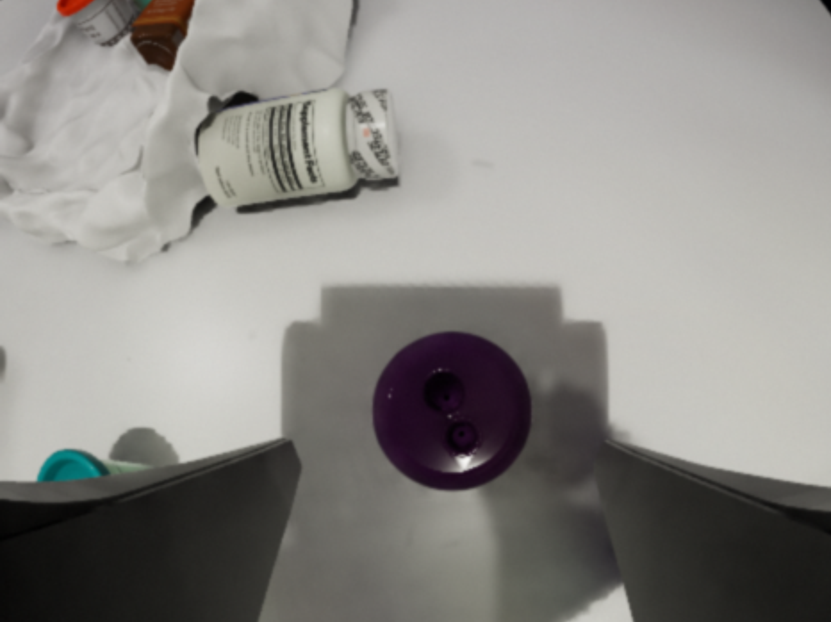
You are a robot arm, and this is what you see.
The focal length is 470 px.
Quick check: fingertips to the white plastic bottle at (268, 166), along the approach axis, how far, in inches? 4.3 in
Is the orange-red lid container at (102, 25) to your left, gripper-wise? Yep
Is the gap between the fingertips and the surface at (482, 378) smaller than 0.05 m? Yep
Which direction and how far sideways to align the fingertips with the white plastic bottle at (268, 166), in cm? 7.4 cm to the left
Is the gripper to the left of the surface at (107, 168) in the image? Nope
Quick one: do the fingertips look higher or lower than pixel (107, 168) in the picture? Lower
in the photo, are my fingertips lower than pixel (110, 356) Yep
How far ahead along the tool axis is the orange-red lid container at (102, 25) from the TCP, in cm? 23.4 cm
